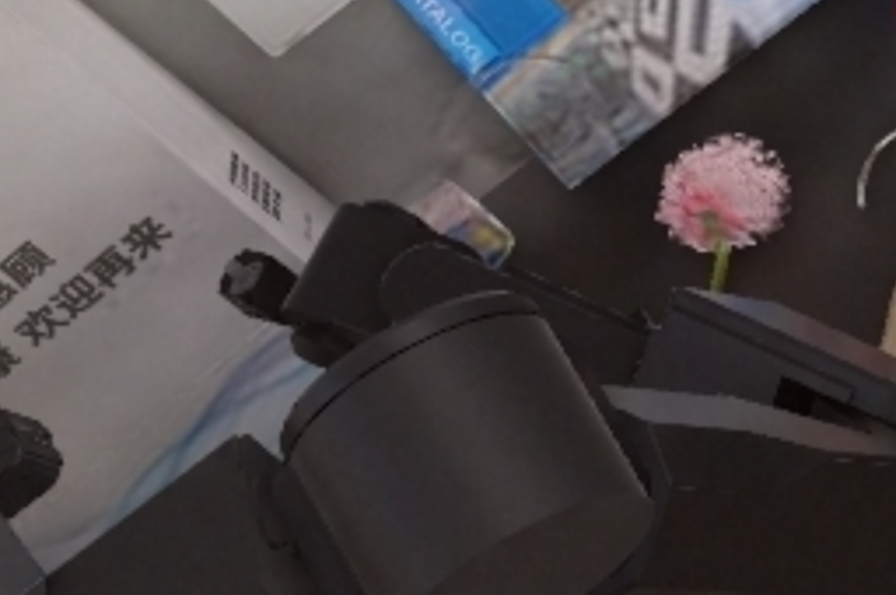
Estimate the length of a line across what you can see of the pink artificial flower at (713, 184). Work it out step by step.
Physical span ≈ 5.7 cm
Endpoints: (686, 150), (758, 240)
Span in pixels = √((758 − 686)² + (240 − 150)²) = 115 px
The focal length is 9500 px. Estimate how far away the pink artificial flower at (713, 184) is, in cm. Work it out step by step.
Distance = focal length × physical span / span in pixels = 9500 × 5.7 / 115 = 470.9 cm
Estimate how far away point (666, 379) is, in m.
4.212
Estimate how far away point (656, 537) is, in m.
3.913
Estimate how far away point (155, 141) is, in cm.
467.0
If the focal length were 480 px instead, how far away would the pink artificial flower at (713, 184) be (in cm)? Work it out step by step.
Distance = focal length × physical span / span in pixels = 480 × 5.7 / 115 = 23.8 cm
